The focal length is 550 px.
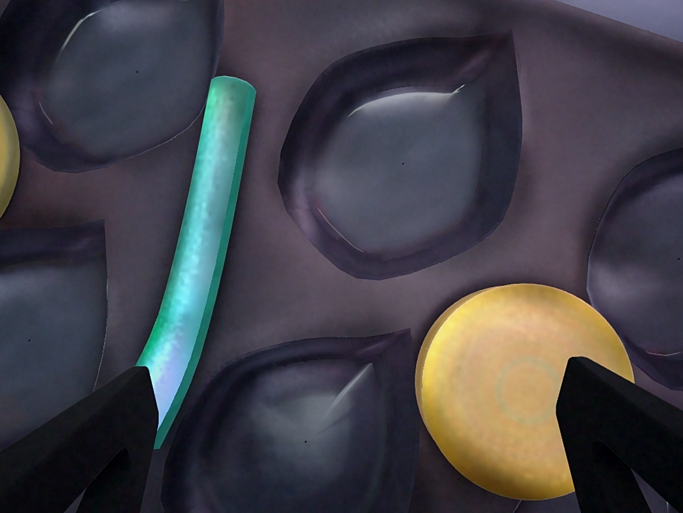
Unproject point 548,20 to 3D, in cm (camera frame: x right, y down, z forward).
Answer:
(6.5, -7.4, 17.2)

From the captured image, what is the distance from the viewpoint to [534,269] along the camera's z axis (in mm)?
164

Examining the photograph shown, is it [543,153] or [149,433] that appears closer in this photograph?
[149,433]

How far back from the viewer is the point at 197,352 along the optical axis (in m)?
0.155

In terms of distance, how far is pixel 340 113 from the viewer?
188 millimetres

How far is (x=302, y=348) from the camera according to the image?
170 mm

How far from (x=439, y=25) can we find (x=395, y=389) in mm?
115

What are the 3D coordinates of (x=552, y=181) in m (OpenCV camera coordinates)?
(0.064, -0.023, 0.167)

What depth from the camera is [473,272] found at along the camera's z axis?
164 mm

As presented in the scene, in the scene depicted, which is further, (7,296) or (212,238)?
(7,296)

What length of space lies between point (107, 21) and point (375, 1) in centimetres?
9.4

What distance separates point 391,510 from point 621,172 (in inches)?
4.87

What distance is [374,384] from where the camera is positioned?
0.180 m

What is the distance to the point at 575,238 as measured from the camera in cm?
16.5

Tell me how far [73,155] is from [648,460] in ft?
0.594

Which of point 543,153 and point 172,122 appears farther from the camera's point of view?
point 172,122

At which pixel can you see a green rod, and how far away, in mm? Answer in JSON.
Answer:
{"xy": [221, 161], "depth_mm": 154}

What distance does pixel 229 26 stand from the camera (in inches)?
6.77
